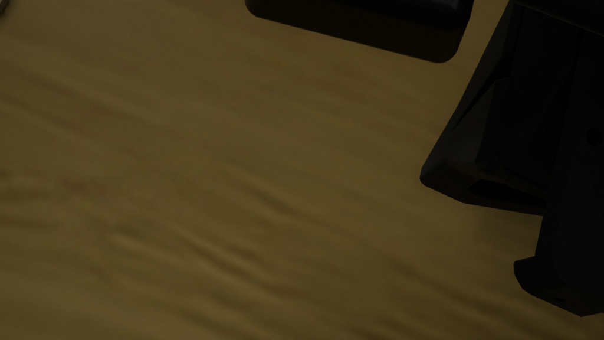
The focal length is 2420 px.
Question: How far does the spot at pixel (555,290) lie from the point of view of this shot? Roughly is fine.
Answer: 47 centimetres

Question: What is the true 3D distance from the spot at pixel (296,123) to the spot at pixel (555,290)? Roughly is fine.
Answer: 18 centimetres

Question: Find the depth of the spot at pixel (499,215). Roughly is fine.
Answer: 62 centimetres

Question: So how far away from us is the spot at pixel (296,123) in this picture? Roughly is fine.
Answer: 64 centimetres

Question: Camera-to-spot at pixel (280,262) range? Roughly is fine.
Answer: 62 centimetres

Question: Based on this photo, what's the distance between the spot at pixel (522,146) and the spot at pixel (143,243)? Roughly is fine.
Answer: 16 centimetres

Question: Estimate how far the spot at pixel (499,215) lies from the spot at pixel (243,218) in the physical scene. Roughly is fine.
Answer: 7 centimetres

